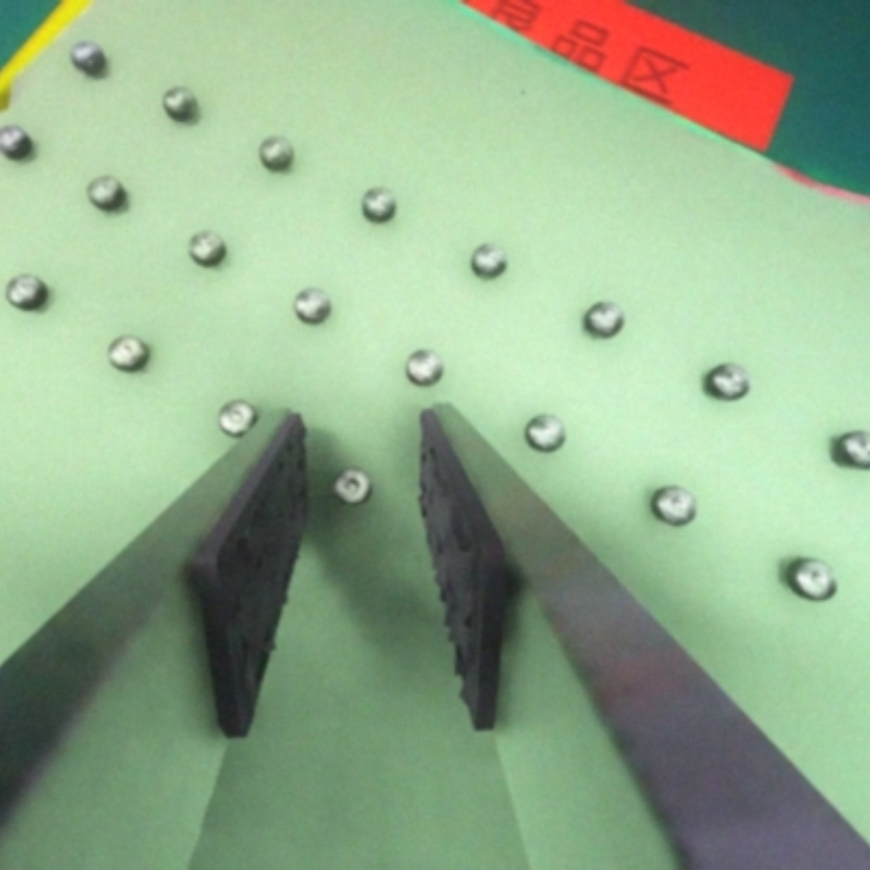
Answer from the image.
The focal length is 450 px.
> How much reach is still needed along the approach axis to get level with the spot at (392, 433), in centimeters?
1.4 cm
